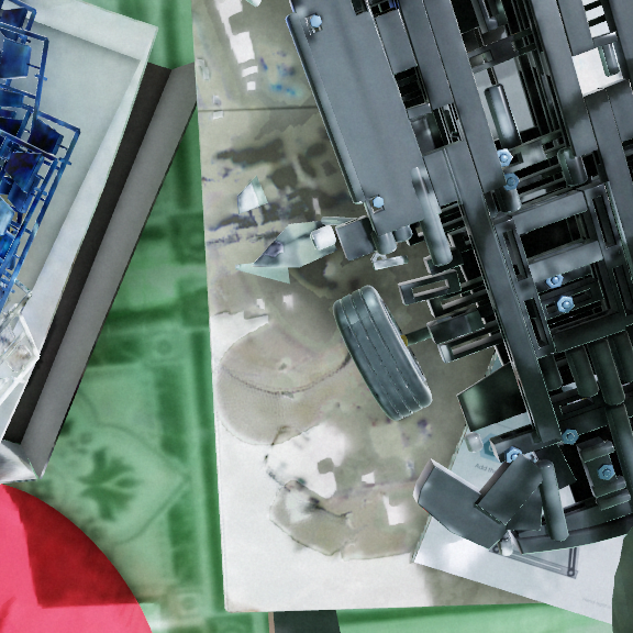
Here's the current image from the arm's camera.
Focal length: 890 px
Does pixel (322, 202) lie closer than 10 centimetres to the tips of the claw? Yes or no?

no

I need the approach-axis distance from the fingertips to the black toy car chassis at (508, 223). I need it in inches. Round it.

It's 8 inches.

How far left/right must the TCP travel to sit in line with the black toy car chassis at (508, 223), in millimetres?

Estimate: 99 millimetres right.

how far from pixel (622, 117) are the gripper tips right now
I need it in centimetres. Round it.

It's 26 centimetres.

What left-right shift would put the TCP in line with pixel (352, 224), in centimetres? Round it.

Roughly 4 centimetres right for pixel (352, 224).

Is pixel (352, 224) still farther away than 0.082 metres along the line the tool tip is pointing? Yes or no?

yes

